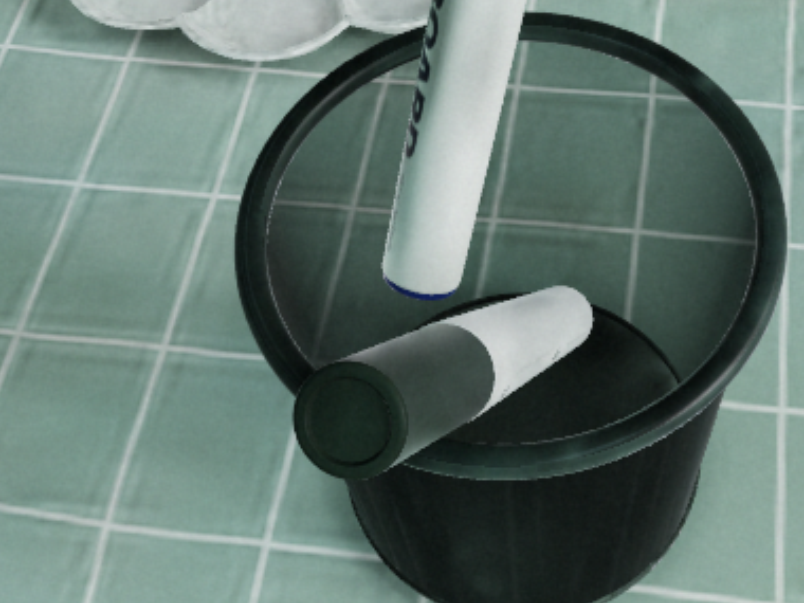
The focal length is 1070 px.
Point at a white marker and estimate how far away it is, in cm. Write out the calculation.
Location: (458, 41)
Edges: (418, 63), (507, 83)
Size in the image = √((507 - 418)² + (83 - 63)²) = 91 px
Actual size ≈ 1.5 cm
Distance = focal length · actual size / size in the image = 1070 · 1.5 / 91 = 17.6 cm
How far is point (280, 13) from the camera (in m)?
0.32
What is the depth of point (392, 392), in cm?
12.3
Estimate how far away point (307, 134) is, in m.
0.18
